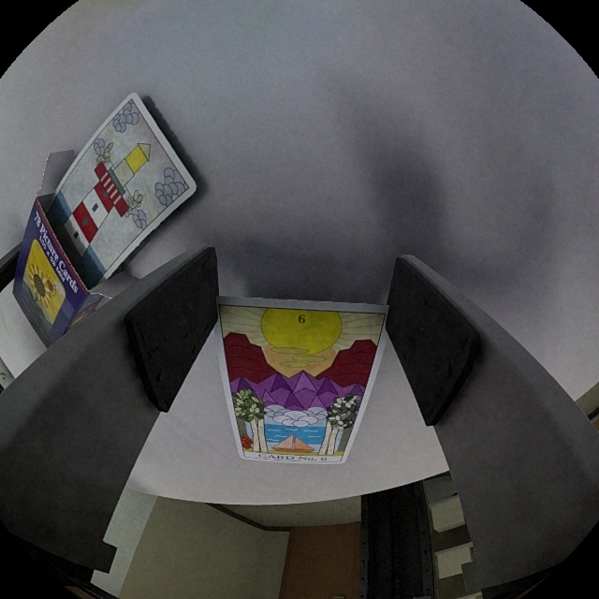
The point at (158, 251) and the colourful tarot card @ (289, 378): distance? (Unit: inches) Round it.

3 inches

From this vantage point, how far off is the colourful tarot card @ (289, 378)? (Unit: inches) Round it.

4 inches

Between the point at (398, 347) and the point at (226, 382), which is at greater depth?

The point at (226, 382)

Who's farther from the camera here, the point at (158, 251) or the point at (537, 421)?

The point at (158, 251)

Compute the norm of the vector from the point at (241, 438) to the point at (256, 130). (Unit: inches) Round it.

5 inches

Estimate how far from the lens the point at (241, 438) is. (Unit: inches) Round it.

4 inches

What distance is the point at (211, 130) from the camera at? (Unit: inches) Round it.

3 inches

